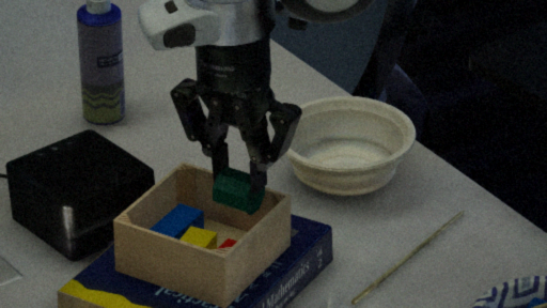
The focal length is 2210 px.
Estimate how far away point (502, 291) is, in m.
2.22
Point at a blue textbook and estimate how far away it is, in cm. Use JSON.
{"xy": [313, 249], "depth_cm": 227.9}
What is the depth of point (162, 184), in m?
2.27
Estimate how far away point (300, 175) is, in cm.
243.3
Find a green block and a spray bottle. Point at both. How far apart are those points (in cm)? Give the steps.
Green block: pixel (228, 184), depth ≈ 222.0 cm
Spray bottle: pixel (100, 75), depth ≈ 252.7 cm
Gap in the image plane ≈ 19.4 cm
Depth gap = 252.7 - 222.0 = 30.7 cm
Straight-line distance = sqrt(gap in the image plane^2 + depth gap^2) = sqrt(19.4^2 + 30.7^2) = 36.3 cm
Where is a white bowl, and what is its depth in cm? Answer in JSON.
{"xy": [369, 143], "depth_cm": 249.9}
